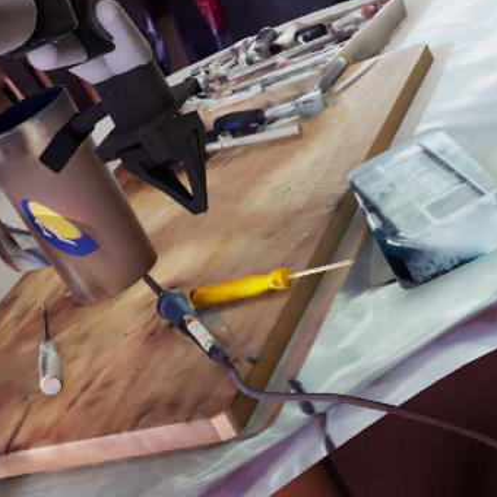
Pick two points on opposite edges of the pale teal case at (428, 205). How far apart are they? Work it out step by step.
Real size ~ 10.5 cm
Endpoints: (374, 233), (490, 175)
Size in the image = sqrt((490 - 374)**2 + (233 - 175)**2) = 130 px
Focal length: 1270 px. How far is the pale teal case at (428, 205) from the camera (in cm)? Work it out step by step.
Distance from the camera = focal length * real size / size in the image = 1270 * 10.5 / 130 = 102.6 cm
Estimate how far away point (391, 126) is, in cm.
135.7
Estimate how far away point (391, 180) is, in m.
1.136
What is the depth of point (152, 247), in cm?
132.7
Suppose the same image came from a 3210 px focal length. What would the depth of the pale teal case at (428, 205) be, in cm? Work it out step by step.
Distance from the camera = focal length * real size / size in the image = 3210 * 10.5 / 130 = 259.3 cm
